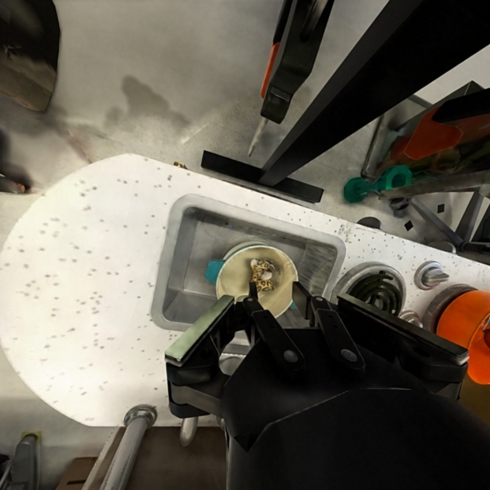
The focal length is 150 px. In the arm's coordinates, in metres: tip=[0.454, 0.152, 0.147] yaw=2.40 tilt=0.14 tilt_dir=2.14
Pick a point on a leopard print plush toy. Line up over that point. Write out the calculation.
Leopard print plush toy: pixel (257, 267)
Where the gripper would land: (256, 265)
Error right in the picture ≈ 0.002 m
Error up in the picture ≈ -0.002 m
Picture right, in the arm's axes = (cos(yaw), sin(yaw)) = (cos(2.40), sin(2.40)) = (-0.737, 0.675)
Picture up, in the arm's axes = (-sin(yaw), cos(yaw)) = (-0.675, -0.737)
Move = error right · picture right + error up · picture up = 0.002 · (-0.737, 0.675) + (-0.002) · (-0.675, -0.737) = (0.000, 0.003) m
Target = tip + move = (0.454, 0.152) + (0.000, 0.003) = (0.454, 0.155) m
Length of the move = √(0.000² + 0.003²) = 0.003 m
Lined up before moving (within 0.02 m)? 0.003 < 0.02, so yes
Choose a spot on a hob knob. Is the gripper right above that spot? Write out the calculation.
Hob knob: pixel (432, 279)
Where the gripper would land: (256, 265)
Error right in the picture ≈ 0.282 m
Error up in the picture ≈ -0.020 m
Picture right, in the arm's axes = (cos(yaw), sin(yaw)) = (cos(2.40), sin(2.40)) = (-0.737, 0.675)
Picture up, in the arm's axes = (-sin(yaw), cos(yaw)) = (-0.675, -0.737)
Move = error right · picture right + error up · picture up = 0.282 · (-0.737, 0.675) + (-0.020) · (-0.675, -0.737) = (-0.194, 0.205) m
Target = tip + move = (0.454, 0.152) + (-0.194, 0.205) = (0.260, 0.357) m
Length of the move = √((-0.194)² + 0.205²) = 0.282 m
Lined up (within 0.02 m)? 0.282 ≥ 0.02, so no
